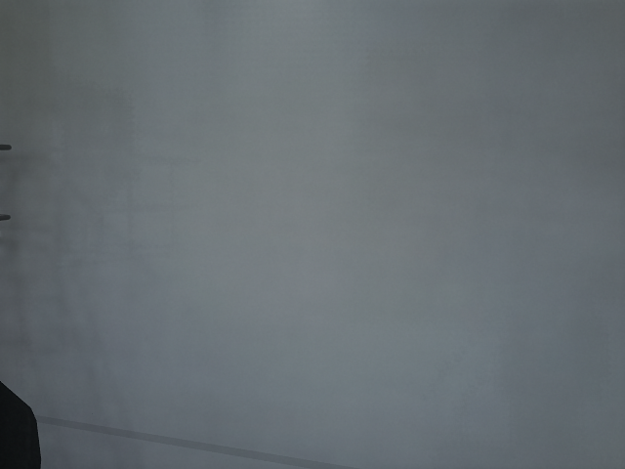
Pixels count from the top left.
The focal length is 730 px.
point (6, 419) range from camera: 9.2 centimetres.
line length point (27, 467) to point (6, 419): 1.1 centimetres.
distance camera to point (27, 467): 9.9 centimetres.
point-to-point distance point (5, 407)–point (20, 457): 0.9 centimetres.
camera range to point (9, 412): 9.3 centimetres.
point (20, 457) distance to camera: 9.7 centimetres.
